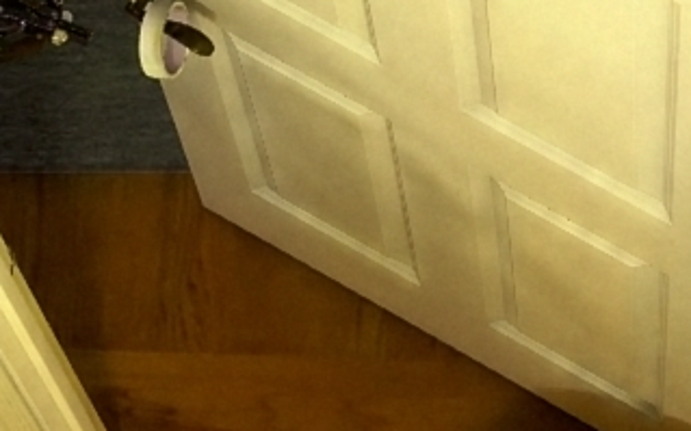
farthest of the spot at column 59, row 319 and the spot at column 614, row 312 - the spot at column 59, row 319
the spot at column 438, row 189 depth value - 4.0 m
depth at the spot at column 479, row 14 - 3.4 m
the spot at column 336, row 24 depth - 3.6 m
